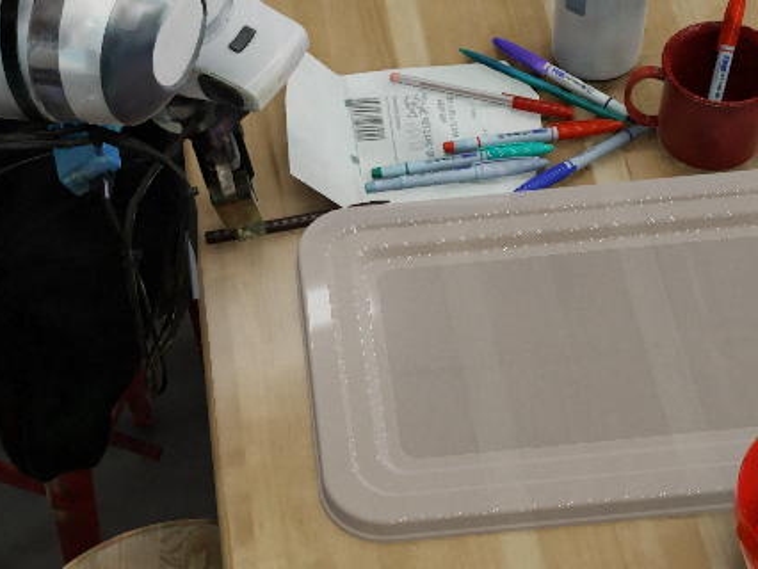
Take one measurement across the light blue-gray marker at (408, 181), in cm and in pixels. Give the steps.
Actual span ≈ 9.0 cm
Edge pixels: (364, 188), (481, 171)
Span in pixels = sqrt((481 - 364)^2 + (188 - 171)^2) = 118 px
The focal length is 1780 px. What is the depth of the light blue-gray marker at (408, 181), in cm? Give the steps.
Distance from the camera = focal length * actual span / span in pixels = 1780 * 9.0 / 118 = 135.8 cm
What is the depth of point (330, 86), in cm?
141.2
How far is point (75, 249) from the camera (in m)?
1.654
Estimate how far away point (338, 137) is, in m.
1.376
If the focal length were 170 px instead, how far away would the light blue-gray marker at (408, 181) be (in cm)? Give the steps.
Distance from the camera = focal length * actual span / span in pixels = 170 * 9.0 / 118 = 13.0 cm
